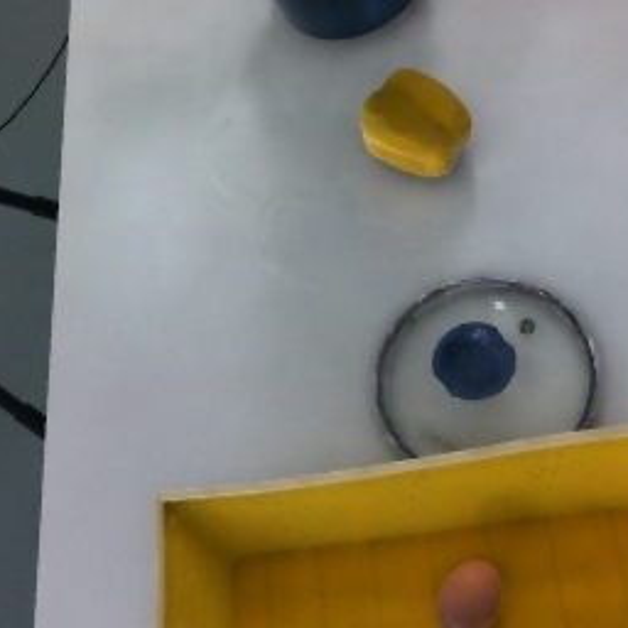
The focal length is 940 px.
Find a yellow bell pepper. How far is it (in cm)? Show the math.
Location: (413, 133)
Edge pixels: (367, 98), (464, 146)
Size in the image = √((464 − 367)² + (146 − 98)²) = 108 px
Actual size ≈ 9.0 cm
Depth = focal length × actual size / size in the image = 940 × 9.0 / 108 = 78.3 cm
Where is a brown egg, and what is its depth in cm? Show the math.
Location: (462, 597)
Edge pixels: (436, 601), (502, 601)
Size in the image = 502 − 436 = 66 px
Actual size ≈ 4.5 cm
Depth = focal length × actual size / size in the image = 940 × 4.5 / 66 = 64.1 cm
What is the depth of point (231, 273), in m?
0.87
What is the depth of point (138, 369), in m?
0.87
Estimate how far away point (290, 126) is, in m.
0.89
